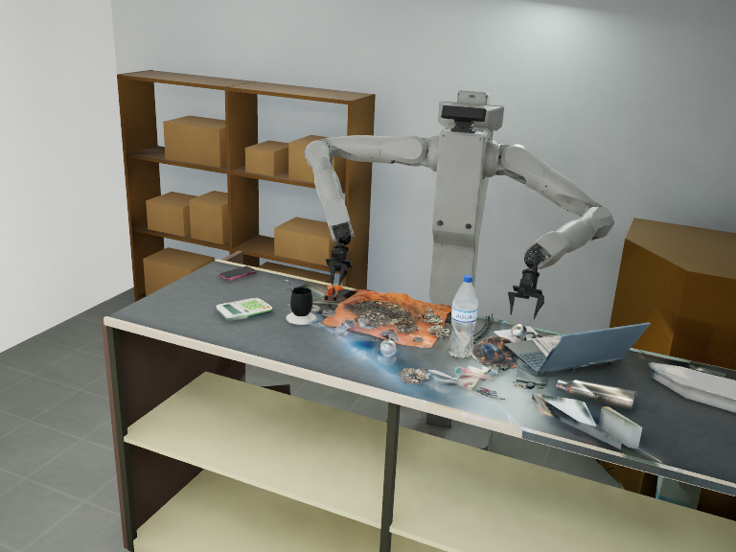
Report the depth value at the steel flask at <607, 395>. Use meters.
2.26 metres from the camera.
Which is nearest the camera out of point <319, 317> and the laptop at <568, 354>?
the laptop at <568, 354>
I'm trying to tell which is farther from the camera, point <217, 130> or point <724, 299>.
Point <217, 130>, it's more distant.
how far away is point <591, 412> from the laptop at <568, 354>
Use meters.
Approximately 0.20 metres.
What's the z-distance of the orange cloth at <415, 309> from the camera (meters)?
2.88 metres from the camera.
What's the distance to point <203, 354> from the camera position (meters)?
Depth: 3.33 metres.
